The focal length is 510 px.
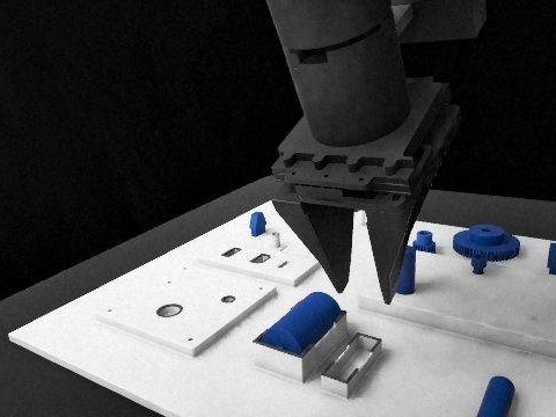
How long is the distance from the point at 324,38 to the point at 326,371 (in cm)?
20.4

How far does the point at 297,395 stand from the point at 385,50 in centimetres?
21.3

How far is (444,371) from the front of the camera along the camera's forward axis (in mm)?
340

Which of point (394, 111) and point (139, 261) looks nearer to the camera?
point (394, 111)

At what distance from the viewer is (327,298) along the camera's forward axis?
37.7 centimetres

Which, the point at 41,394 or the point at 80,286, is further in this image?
the point at 80,286

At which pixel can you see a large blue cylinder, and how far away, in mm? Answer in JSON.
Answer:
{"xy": [322, 313], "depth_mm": 364}

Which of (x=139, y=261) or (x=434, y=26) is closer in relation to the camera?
(x=434, y=26)

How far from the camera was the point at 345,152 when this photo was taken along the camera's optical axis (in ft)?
0.876

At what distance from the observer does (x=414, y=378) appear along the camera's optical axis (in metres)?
0.335

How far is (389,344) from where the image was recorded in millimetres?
372

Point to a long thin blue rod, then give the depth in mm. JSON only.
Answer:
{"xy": [495, 400], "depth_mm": 290}

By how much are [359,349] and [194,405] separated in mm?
123

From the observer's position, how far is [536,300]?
1.287 ft

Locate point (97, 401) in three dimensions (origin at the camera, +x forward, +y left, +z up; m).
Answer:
(0.342, 0.120, -0.128)

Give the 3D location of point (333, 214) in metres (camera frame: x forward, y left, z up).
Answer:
(0.313, -0.033, -0.004)

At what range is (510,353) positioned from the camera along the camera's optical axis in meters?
0.354

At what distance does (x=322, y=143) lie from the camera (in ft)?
0.915

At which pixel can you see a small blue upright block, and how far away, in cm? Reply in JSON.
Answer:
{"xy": [260, 220], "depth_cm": 58.5}

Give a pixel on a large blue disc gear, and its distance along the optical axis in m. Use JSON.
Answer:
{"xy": [494, 240], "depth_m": 0.499}

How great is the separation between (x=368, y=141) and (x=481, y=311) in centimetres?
19.1
